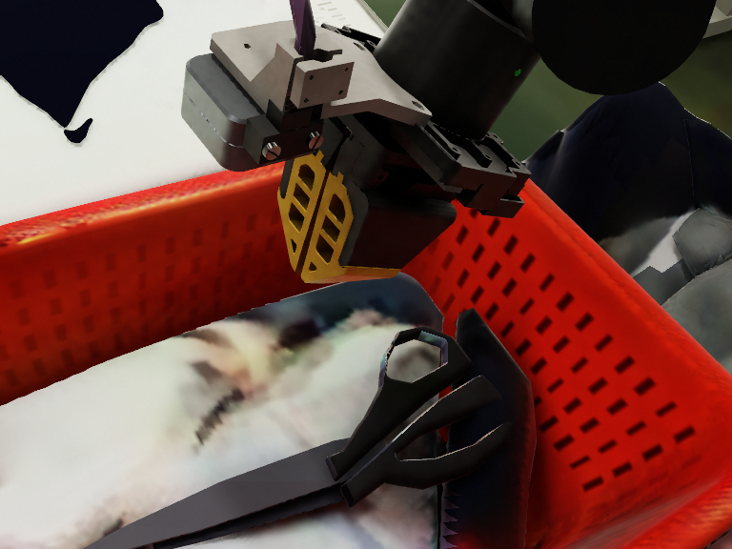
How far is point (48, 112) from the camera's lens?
1.818ft

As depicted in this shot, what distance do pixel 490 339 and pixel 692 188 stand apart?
2.939 feet

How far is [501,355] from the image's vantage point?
60.2 centimetres

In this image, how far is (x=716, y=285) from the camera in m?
1.373

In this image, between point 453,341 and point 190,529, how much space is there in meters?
0.189

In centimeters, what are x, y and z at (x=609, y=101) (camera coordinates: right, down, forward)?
(32.1, -22.8, 136.8)

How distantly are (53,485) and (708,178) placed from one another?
1.104 metres

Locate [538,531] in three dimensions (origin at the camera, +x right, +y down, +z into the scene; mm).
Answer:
(99, 148, 597)

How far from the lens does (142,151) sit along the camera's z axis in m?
0.558

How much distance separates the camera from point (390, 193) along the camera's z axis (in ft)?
1.375

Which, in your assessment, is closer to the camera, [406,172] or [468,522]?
[406,172]

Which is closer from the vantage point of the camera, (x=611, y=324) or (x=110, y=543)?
(x=110, y=543)

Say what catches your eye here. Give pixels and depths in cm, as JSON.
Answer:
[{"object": "black scissors", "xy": [310, 476], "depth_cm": 52.4}]

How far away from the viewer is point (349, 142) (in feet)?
1.332

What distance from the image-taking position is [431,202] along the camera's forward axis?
43.8cm

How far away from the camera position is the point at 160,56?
0.608 metres

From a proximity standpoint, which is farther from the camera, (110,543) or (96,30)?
(96,30)
